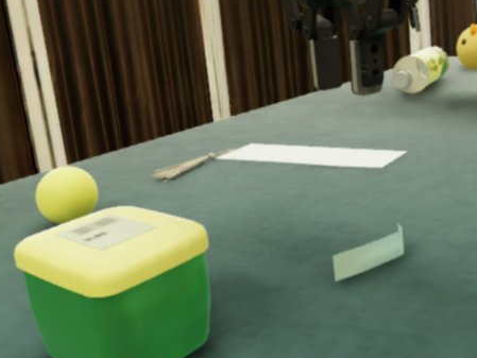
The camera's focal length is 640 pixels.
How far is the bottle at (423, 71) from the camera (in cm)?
110.5
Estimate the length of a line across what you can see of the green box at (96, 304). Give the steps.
True size ≈ 9.4 cm
Endpoints: (37, 325), (207, 268)
Size in pixels = √((207 − 37)² + (325 − 268)²) = 179 px
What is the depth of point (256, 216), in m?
0.54
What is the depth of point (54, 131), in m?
1.18
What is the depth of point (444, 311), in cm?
36.0
